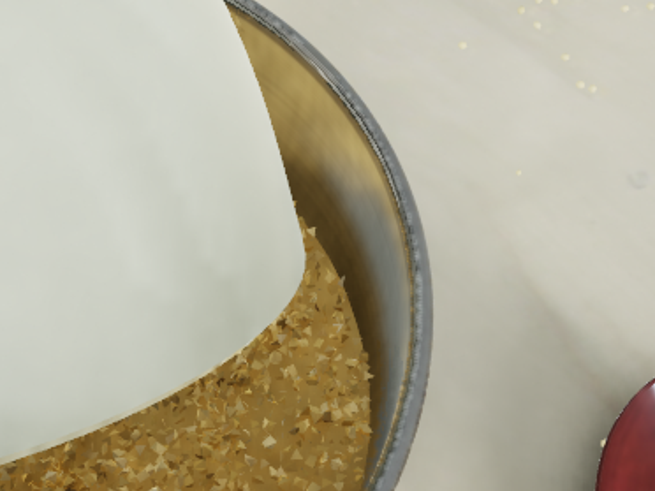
Prompt: What's the range from the camera to the point at (176, 247)?
1) 7.2 cm
2) 12.0 cm
3) 4.3 cm
Response: 2

Prompt: In this picture, how far from the camera is the point at (210, 382)?
1) 40.4 cm
2) 18.6 cm
Response: 2

Prompt: How far back from the lens is the point at (180, 278)?
1) 8.0 cm
2) 12.0 cm
Response: 2

Prompt: How far does the point at (620, 234) lie from the point of view of this shot?
1) 9.2 cm
2) 15.5 cm
3) 26.2 cm
4) 44.3 cm
Response: 3

Prompt: Is the point at (252, 463) at a shallower depth than the point at (138, 141)?
1) Yes
2) No
Response: 2

